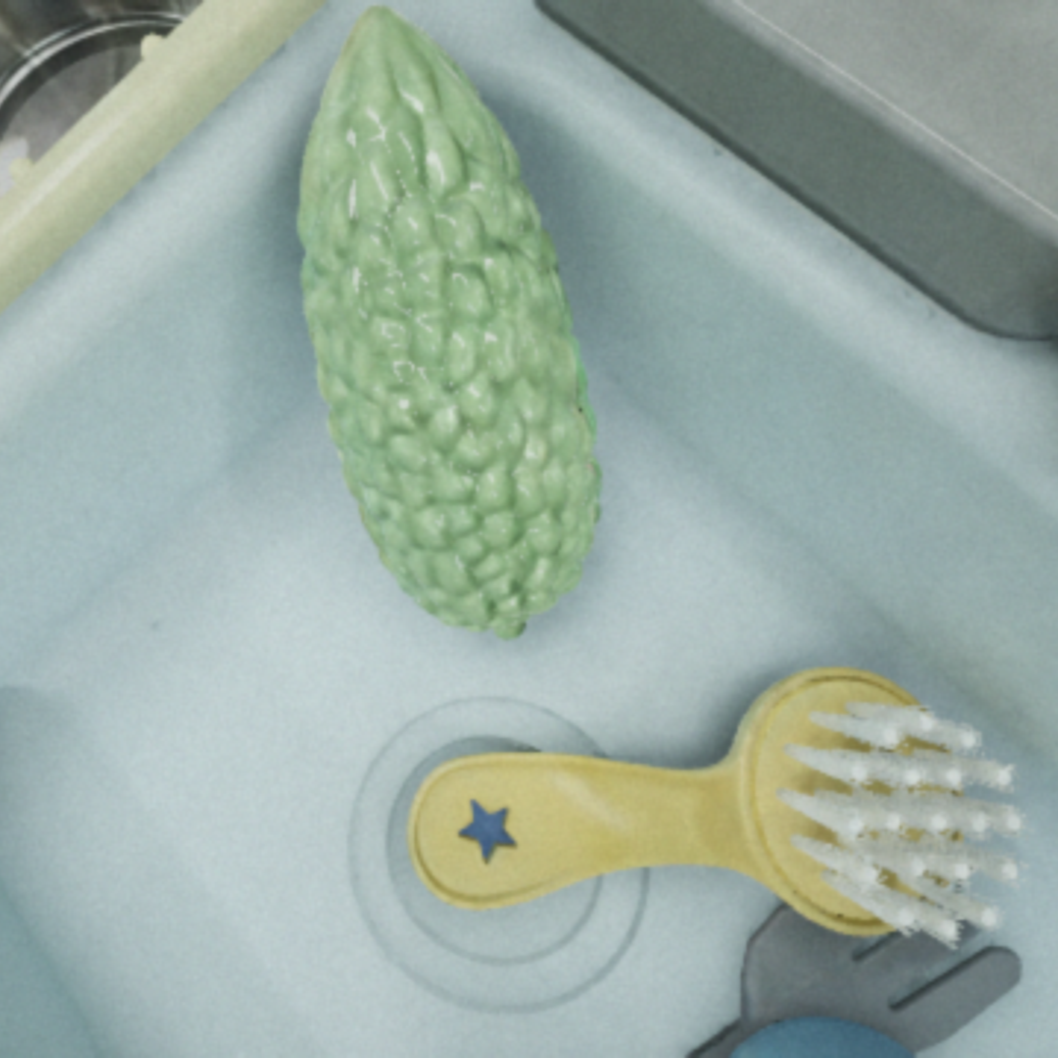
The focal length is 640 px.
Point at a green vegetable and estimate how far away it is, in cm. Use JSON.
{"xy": [448, 245], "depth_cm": 8.1}
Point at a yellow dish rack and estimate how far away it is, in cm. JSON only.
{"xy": [51, 186], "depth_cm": 8.5}
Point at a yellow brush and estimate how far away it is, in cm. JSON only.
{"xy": [850, 762], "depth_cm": 9.1}
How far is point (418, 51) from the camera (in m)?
0.080
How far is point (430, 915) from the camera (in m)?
0.130
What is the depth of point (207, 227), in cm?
9.4
